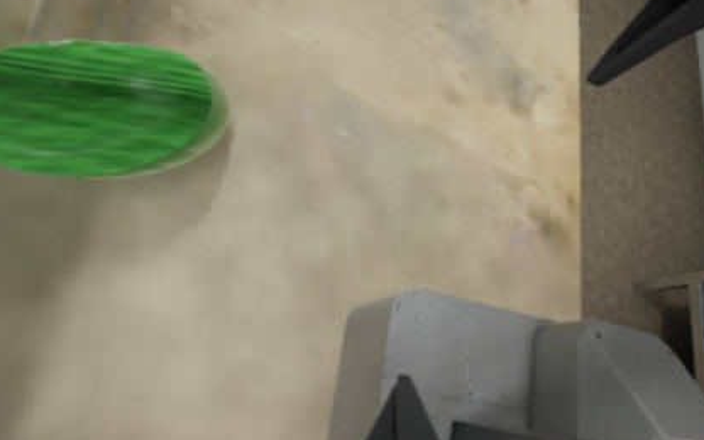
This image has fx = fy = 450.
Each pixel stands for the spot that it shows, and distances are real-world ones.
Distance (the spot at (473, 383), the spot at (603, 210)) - 0.874 metres
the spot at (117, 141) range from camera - 0.586 metres
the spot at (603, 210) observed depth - 1.267 metres
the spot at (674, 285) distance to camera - 1.115 metres
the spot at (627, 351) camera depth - 0.629 metres
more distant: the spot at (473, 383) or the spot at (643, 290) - the spot at (643, 290)
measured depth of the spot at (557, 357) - 0.665 metres
